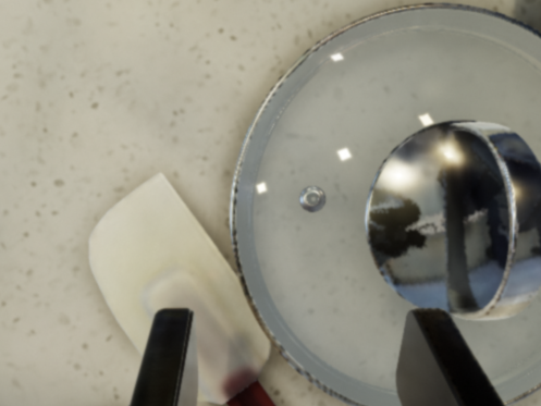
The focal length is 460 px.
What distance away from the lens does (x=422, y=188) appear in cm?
17.2

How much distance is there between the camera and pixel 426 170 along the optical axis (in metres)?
0.173

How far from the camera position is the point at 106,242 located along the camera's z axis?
7.30 inches

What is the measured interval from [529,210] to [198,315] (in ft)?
0.402

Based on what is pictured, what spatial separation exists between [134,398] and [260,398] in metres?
0.137

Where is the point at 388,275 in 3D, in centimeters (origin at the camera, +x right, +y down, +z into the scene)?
(4.4, 2.7, 17.7)

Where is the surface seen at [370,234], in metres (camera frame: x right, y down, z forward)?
(0.037, 0.012, 0.175)

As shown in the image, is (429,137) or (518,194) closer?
(518,194)

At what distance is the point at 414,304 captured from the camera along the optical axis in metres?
0.180

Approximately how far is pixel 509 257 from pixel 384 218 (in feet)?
0.144

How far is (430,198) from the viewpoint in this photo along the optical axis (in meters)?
0.171

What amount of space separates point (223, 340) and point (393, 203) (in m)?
0.086

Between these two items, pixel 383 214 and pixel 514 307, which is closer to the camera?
pixel 514 307

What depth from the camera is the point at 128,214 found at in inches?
7.34

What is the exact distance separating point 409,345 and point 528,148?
0.093 meters

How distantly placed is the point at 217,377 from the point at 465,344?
129 mm

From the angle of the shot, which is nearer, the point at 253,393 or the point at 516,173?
the point at 516,173

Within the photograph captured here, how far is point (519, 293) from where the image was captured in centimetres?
14.8

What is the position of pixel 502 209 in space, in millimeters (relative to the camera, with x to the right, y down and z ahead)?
(84, 2, 174)

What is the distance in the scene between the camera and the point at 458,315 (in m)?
0.174

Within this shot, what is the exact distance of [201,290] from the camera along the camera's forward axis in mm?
187
